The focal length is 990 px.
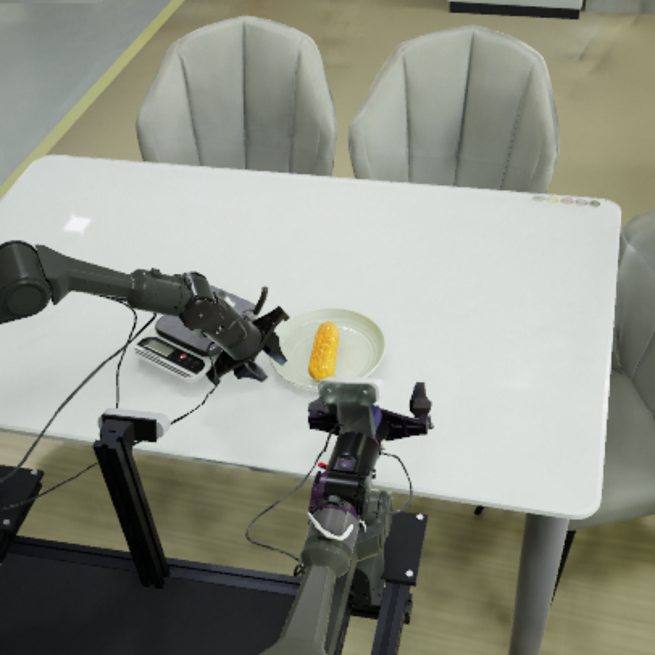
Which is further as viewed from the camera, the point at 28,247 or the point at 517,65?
the point at 517,65

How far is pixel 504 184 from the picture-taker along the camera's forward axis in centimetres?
221.6

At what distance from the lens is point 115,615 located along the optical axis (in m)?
1.353

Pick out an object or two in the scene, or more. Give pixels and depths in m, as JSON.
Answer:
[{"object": "corn", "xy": [318, 371], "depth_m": 1.585}]

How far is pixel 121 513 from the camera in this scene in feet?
4.176

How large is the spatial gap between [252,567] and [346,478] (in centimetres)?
113.7

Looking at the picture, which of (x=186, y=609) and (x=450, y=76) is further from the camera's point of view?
(x=450, y=76)

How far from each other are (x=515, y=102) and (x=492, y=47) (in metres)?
0.131

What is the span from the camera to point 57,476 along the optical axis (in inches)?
97.72

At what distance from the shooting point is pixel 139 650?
51.57 inches

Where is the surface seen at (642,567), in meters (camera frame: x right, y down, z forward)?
(0.688, 0.522, 2.156)

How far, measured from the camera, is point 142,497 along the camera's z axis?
4.192 ft

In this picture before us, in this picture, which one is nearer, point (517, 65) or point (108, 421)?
point (108, 421)

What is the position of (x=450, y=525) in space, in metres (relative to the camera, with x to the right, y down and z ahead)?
(0.284, 0.454, 2.279)

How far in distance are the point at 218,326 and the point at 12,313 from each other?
30.1cm

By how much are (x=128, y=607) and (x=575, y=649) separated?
1.061 metres

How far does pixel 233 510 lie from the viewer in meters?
2.360

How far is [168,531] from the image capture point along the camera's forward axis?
232.9 centimetres
